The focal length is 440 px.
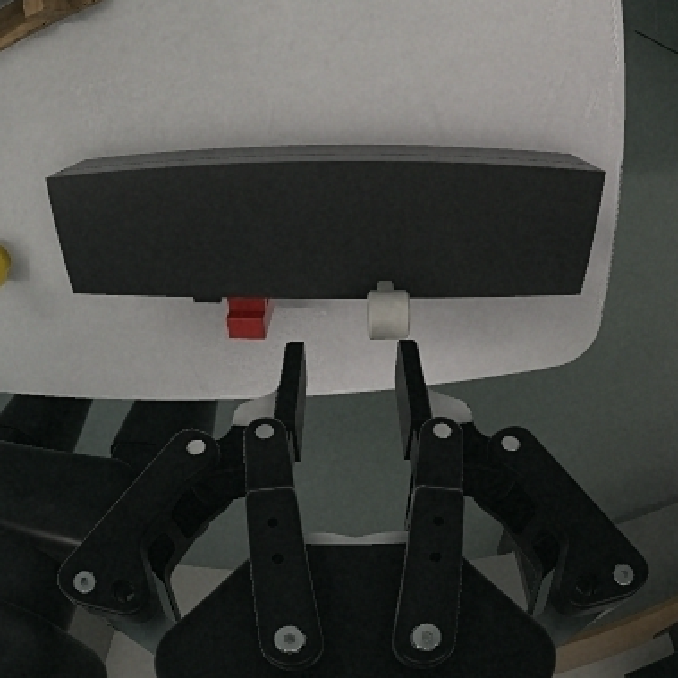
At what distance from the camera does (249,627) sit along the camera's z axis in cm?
7.7

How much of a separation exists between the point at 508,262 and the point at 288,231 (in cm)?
9.7

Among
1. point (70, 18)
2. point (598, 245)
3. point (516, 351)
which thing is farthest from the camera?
point (516, 351)

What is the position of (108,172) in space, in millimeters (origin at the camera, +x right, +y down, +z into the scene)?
(-101, -68, 161)

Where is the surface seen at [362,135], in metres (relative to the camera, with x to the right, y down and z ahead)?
(0.011, -0.094, 0.185)

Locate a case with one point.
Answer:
[364, 213]

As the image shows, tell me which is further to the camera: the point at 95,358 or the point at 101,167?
the point at 95,358

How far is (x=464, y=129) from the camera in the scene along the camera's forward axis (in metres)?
0.18

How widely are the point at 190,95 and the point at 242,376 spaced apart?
16.8 centimetres

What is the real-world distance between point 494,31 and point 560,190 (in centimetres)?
8.0

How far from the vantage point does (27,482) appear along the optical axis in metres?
0.38

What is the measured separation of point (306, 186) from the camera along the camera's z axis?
16.4 centimetres

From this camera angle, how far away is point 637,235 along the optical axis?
1.01m

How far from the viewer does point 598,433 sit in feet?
4.86

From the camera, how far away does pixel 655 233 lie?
100.6cm

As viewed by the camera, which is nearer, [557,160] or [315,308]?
[557,160]

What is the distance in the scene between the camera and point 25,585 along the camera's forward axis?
0.31 m

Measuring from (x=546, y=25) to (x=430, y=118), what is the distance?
0.250 ft
